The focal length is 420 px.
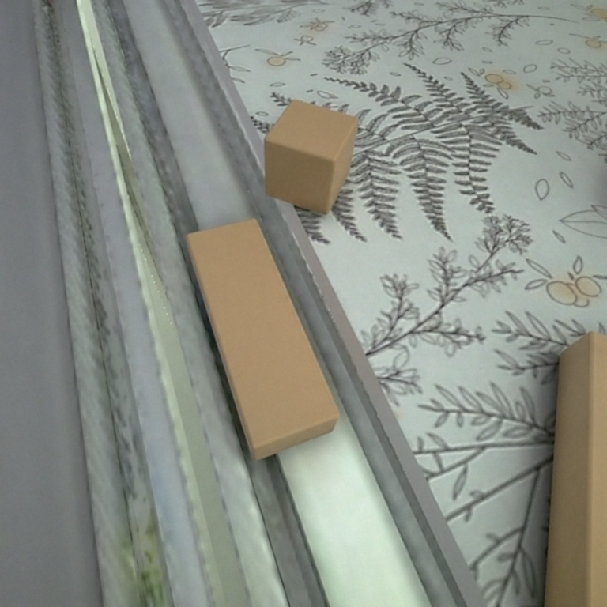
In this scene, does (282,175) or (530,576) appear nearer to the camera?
(530,576)

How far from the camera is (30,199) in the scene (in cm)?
17.8

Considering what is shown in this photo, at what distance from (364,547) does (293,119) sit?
4.98 inches

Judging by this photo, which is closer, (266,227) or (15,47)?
(266,227)

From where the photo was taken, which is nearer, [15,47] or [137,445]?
[137,445]

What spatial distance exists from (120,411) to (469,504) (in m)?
0.128

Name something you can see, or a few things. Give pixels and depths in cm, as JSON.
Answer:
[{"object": "small wooden block", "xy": [323, 145], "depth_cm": 13.1}]

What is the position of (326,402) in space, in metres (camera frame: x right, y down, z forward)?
(0.006, 0.026, 0.110)

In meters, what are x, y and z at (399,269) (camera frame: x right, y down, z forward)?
(0.032, -0.011, 0.138)

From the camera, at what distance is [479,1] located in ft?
0.823

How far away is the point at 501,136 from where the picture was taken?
0.181 m

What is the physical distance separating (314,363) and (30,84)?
24.4 centimetres

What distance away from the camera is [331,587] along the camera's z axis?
10.2 centimetres

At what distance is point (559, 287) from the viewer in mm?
139

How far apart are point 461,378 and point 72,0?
1.253 feet

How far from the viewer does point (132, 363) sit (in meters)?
0.166

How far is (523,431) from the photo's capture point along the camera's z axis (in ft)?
0.368

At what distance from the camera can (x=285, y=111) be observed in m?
0.139
